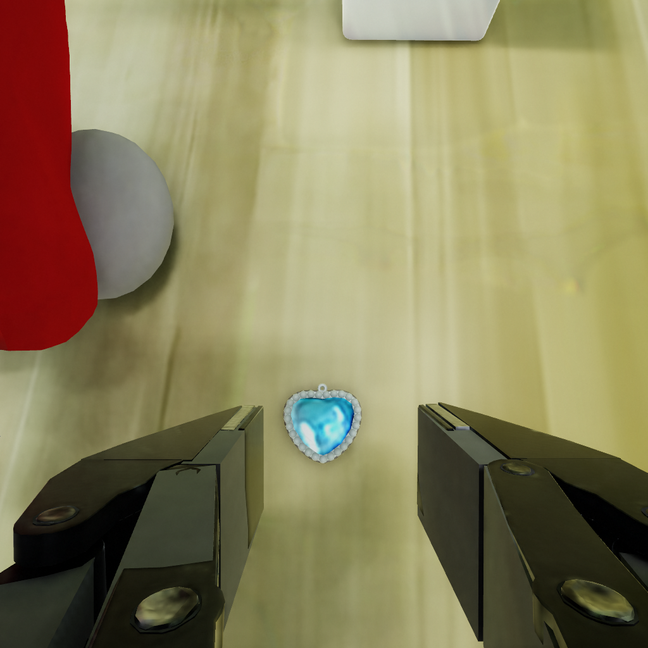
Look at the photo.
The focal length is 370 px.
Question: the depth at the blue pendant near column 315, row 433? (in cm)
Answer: 15.1

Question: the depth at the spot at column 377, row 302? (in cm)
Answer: 17.5

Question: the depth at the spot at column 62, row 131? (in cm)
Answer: 12.3

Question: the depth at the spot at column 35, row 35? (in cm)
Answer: 10.4

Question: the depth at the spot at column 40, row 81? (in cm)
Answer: 10.7

